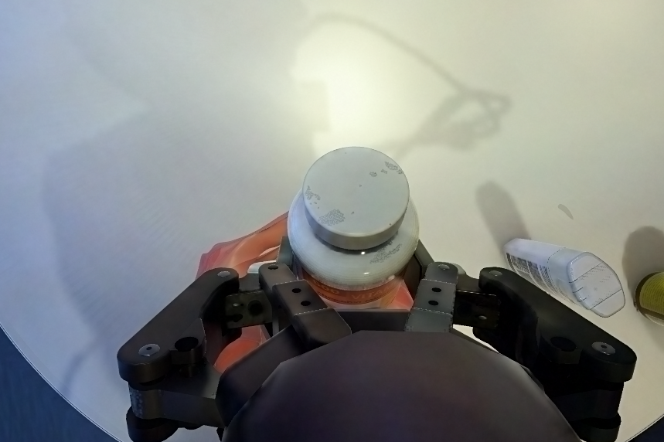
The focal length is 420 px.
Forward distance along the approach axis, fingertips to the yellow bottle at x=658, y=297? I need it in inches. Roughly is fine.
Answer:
5
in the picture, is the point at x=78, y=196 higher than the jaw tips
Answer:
yes
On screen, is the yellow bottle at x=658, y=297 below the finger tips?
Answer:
yes
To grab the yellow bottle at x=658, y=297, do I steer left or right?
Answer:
right
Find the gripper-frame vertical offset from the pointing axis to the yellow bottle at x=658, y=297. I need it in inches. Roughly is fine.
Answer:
down 4
